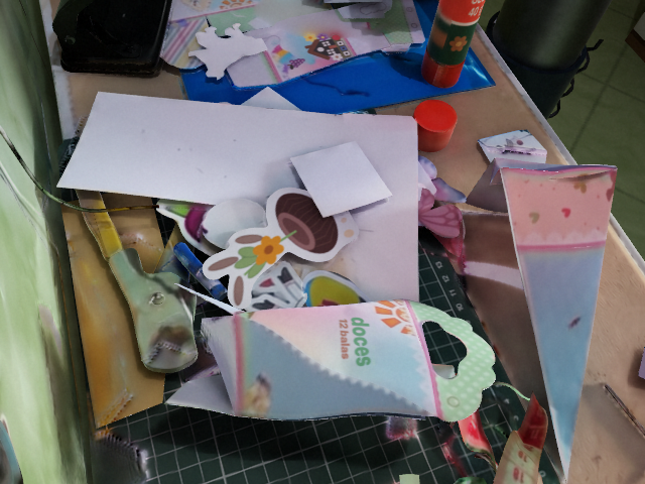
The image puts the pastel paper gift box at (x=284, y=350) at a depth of 249 millimeters.
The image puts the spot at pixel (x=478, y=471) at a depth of 294 millimeters.
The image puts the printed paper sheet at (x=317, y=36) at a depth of 452 millimeters.
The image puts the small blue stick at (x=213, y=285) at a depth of 307 millimeters.
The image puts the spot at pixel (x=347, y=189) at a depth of 349 millimeters.
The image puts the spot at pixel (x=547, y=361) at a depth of 304 millimeters.
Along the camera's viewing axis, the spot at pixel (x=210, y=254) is 320 millimeters out.
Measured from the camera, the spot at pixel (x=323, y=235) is 330 millimeters away.
